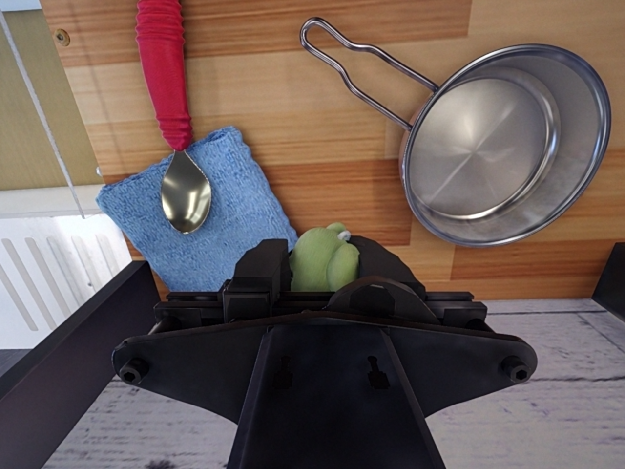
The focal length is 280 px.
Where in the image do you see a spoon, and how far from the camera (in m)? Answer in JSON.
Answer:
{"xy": [161, 32], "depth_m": 0.133}

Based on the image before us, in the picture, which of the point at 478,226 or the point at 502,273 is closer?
the point at 478,226

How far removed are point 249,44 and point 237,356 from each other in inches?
6.08

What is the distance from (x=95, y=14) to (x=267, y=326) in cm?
18.9

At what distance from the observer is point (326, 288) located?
3.74 inches

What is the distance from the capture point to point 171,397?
68mm

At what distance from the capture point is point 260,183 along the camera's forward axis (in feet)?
0.550

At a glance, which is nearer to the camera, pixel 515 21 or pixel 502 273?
pixel 515 21

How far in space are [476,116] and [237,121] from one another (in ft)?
0.448

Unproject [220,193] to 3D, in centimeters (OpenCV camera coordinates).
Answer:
(-5.7, -2.5, 17.3)

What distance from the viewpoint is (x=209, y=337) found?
0.208ft

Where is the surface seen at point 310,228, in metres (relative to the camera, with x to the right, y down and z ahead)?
(-0.001, -0.004, 0.189)

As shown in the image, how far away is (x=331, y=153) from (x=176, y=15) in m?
0.102

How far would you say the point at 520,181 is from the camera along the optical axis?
170mm

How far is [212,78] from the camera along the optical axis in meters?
0.155

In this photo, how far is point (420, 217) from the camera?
5.96 inches

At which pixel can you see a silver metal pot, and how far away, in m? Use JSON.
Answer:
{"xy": [537, 121], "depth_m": 0.157}

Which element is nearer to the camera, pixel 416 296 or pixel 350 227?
pixel 416 296

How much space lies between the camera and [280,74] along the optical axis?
0.153 m
